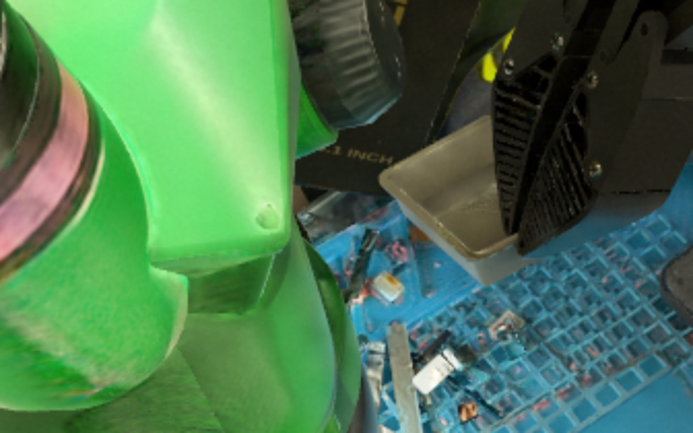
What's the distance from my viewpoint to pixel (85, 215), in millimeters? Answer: 161
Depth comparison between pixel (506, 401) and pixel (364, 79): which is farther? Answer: pixel (506, 401)
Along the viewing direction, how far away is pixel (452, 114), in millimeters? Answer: 457
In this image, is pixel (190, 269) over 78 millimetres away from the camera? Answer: Yes
